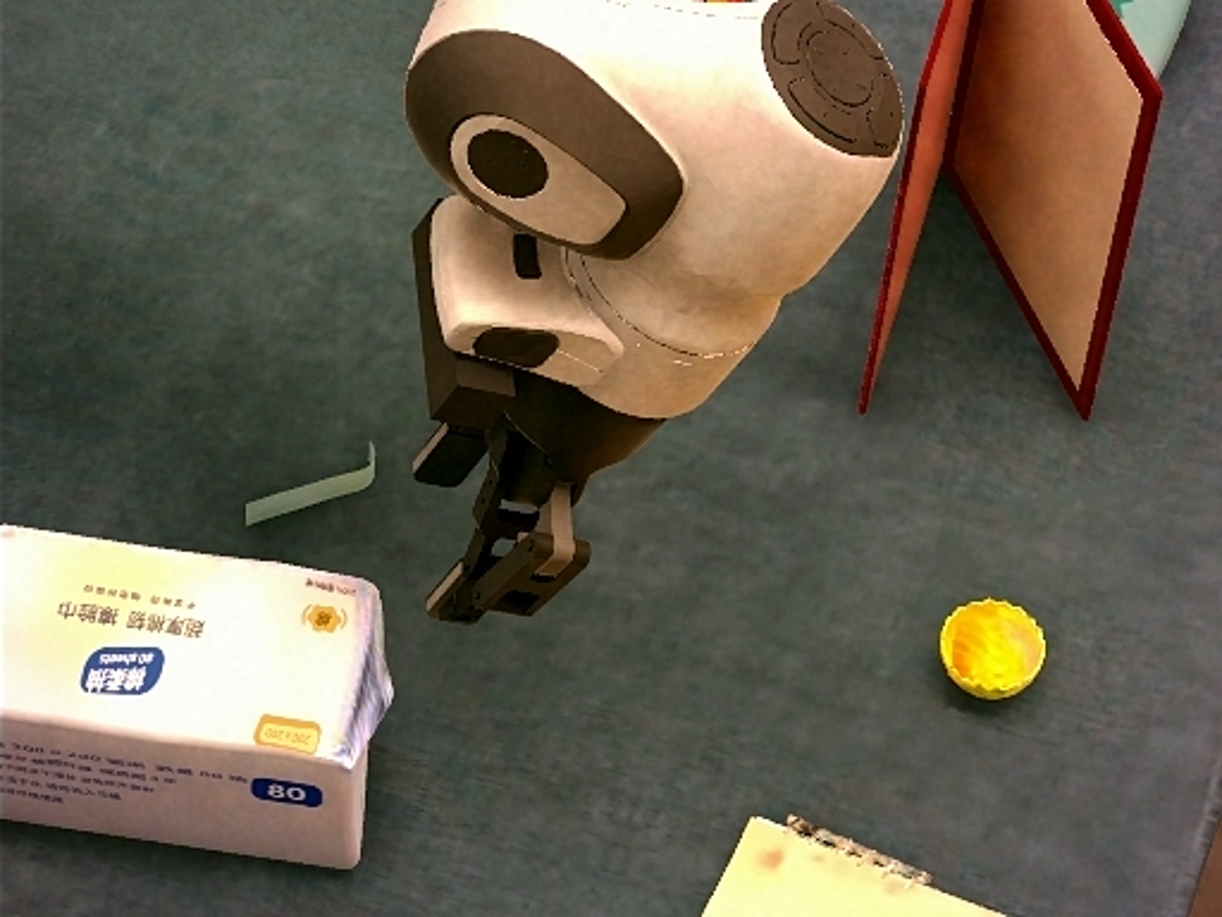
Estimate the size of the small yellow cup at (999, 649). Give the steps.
Real size ≈ 4.7 cm
Endpoints: (940, 649), (1044, 649)
Apparent size = 1044 − 940 = 104 px
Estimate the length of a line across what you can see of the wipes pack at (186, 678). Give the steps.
Real size ≈ 12.9 cm
Endpoints: (163, 842), (205, 554)
Apparent size = √((205 − 163)² + (842 − 554)²) = 291 px
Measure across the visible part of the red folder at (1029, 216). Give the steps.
Real size ≈ 11.0 cm
Endpoints: (897, 191), (1130, 235)
Apparent size = √((1130 − 897)² + (235 − 191)²) = 237 px
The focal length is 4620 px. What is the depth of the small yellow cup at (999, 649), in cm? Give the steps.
Distance = focal length × real size / apparent size = 4620 × 4.7 / 104 = 208.8 cm
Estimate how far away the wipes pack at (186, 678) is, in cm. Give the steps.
Distance = focal length × real size / apparent size = 4620 × 12.9 / 291 = 204.8 cm
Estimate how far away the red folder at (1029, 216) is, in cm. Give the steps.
Distance = focal length × real size / apparent size = 4620 × 11.0 / 237 = 214.4 cm
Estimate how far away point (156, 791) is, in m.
1.98
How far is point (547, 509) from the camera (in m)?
1.87
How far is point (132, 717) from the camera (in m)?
1.94
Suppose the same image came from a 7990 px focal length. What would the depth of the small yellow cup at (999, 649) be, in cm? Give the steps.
Distance = focal length × real size / apparent size = 7990 × 4.7 / 104 = 361.1 cm
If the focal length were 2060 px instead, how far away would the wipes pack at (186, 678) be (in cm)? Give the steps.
Distance = focal length × real size / apparent size = 2060 × 12.9 / 291 = 91.3 cm
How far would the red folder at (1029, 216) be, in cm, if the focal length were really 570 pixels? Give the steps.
Distance = focal length × real size / apparent size = 570 × 11.0 / 237 = 26.5 cm
